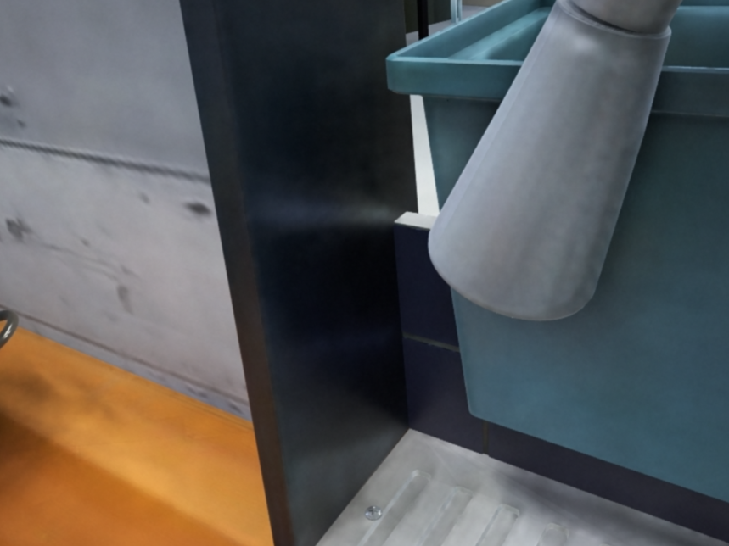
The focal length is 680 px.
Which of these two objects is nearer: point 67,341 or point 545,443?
point 545,443

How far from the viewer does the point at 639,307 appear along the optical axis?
0.163 metres

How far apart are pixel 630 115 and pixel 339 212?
0.110 metres

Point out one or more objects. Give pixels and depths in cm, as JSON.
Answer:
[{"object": "tap spout", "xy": [593, 80], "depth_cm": 11.3}]

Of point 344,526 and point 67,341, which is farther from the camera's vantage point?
point 67,341

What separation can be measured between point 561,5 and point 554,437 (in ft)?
0.432

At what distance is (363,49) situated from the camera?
20.7 centimetres

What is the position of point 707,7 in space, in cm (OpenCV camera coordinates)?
(10.1, -7.9, 20.5)

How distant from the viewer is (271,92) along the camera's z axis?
17.5cm

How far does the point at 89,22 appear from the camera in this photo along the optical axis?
24.0 centimetres

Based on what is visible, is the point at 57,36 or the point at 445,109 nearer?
the point at 445,109

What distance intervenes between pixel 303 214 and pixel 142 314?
14.7 centimetres

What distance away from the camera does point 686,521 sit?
23.4 centimetres

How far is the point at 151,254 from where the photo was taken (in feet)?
0.935

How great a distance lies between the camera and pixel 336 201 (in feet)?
0.689

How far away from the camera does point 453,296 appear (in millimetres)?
195

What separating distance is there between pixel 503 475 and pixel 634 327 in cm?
11.7

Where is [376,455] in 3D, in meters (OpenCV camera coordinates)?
(0.005, 0.073, 0.268)
